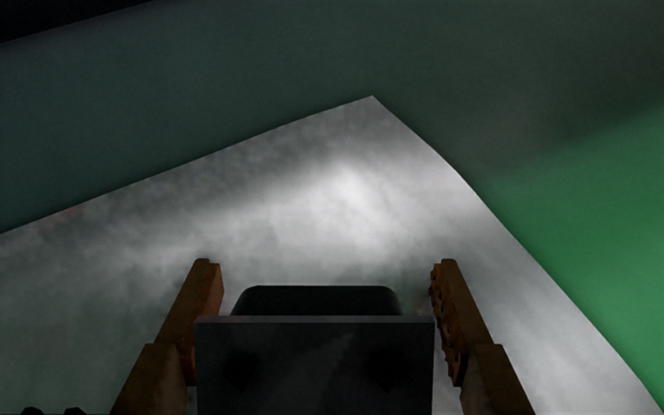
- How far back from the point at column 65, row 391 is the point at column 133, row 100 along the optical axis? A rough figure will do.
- 6 centimetres
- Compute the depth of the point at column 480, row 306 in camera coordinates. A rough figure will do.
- 15 centimetres
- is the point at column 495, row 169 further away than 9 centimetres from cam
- Yes
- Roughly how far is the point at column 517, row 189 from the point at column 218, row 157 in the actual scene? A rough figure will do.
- 11 centimetres
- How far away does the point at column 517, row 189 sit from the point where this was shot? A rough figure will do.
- 18 centimetres
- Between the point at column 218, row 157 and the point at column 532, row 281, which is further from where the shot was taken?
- The point at column 218, row 157
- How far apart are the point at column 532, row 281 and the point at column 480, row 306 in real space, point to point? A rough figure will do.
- 2 centimetres
